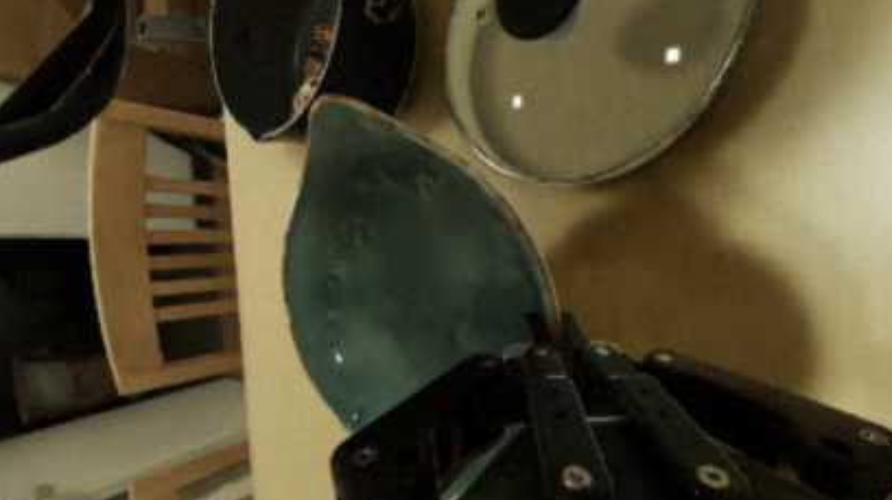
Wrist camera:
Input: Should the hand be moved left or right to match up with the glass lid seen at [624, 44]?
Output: Right.
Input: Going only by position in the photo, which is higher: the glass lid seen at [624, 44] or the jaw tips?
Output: The glass lid seen at [624, 44].
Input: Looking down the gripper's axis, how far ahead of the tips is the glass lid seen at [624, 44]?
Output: 8.3 centimetres.
